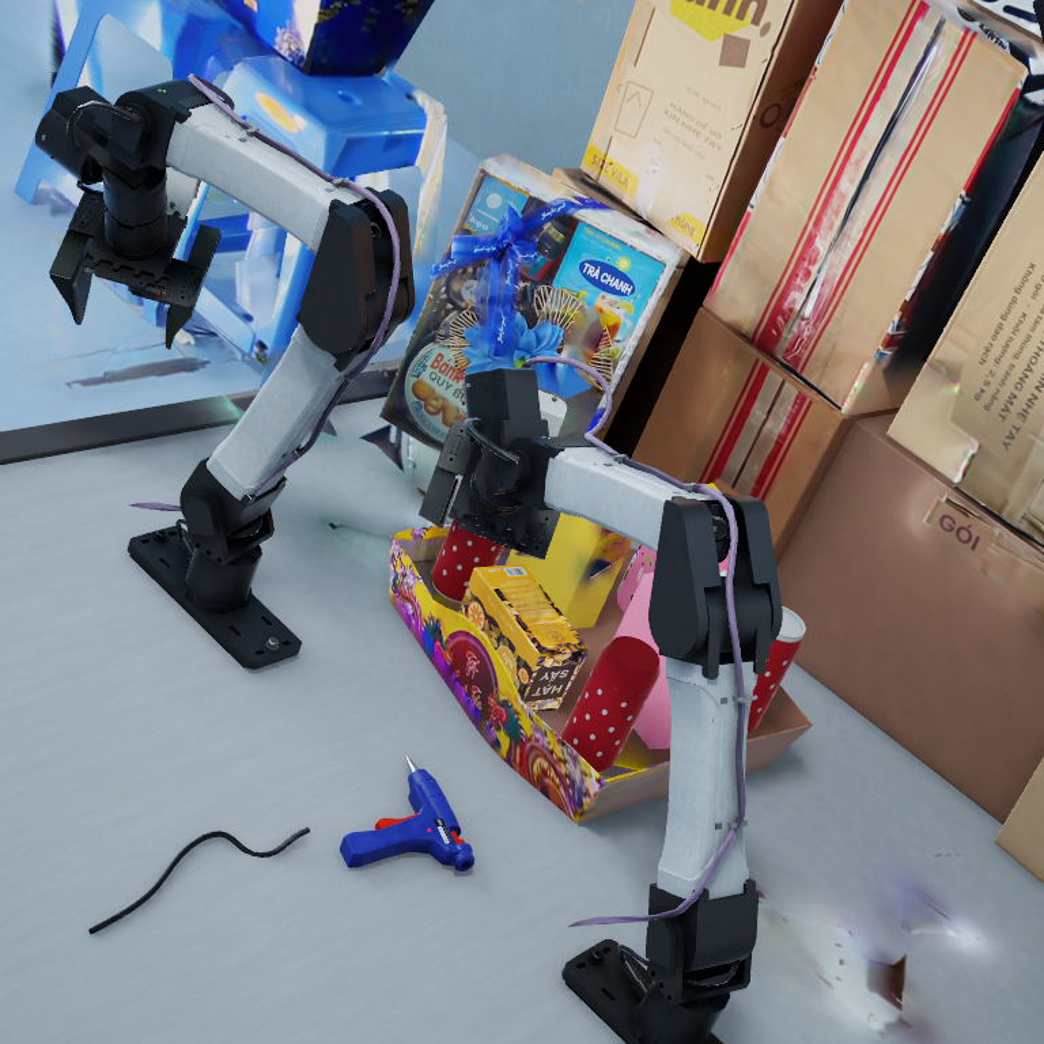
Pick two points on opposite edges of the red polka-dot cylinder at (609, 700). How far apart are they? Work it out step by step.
Physical span ≈ 5.7 cm
Edges: (583, 688), (638, 715)
Span in pixels = √((638 - 583)² + (715 - 688)²) = 61 px
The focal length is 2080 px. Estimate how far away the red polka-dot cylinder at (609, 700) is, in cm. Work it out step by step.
Depth = focal length · physical span / span in pixels = 2080 · 5.7 / 61 = 194.4 cm
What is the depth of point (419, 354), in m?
2.408
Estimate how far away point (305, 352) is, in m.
1.842
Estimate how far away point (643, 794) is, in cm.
200.9
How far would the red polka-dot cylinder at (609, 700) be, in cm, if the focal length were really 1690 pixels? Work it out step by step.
Depth = focal length · physical span / span in pixels = 1690 · 5.7 / 61 = 157.9 cm
